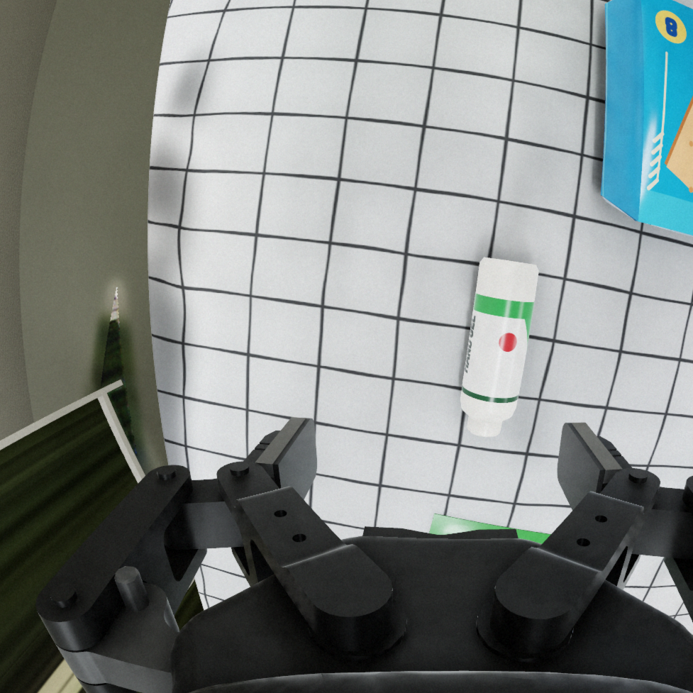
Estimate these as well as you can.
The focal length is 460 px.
Input: how much do i slide the jaws over and up or down so they're lined up on the white bottle seen at (511,303)
(A) right 0.038 metres / down 0.037 metres (B) left 0.038 metres / down 0.037 metres (C) left 0.038 metres / up 0.037 metres (D) right 0.038 metres / up 0.037 metres
Output: (D) right 0.038 metres / up 0.037 metres
Input: In gripper-forward terms, how far away is the white bottle seen at (511,303) from the tips?
(A) 0.044 metres (B) 0.090 metres
Output: (B) 0.090 metres
Input: How far apart are the fingertips and the spot at (263,133)?
(A) 0.213 metres (B) 0.379 metres
Output: (A) 0.213 metres
Input: Could you tell me the side and height adjustment to line the gripper up with the spot at (261,284)?
(A) right 0.108 metres / up 0.044 metres (B) left 0.108 metres / up 0.044 metres (C) right 0.108 metres / down 0.044 metres (D) left 0.108 metres / down 0.044 metres
Output: (B) left 0.108 metres / up 0.044 metres
Input: How far is it, along the gripper's heading, from the fingertips to the spot at (329,198)?
(A) 0.037 metres (B) 0.123 metres (C) 0.068 metres (D) 0.223 metres
Output: (B) 0.123 metres
Input: I'm the arm. In my wrist camera, how far is the spot at (329,198) above or below where I'm pointing?
(A) up 0.095 metres (B) down 0.095 metres
Output: (A) up 0.095 metres
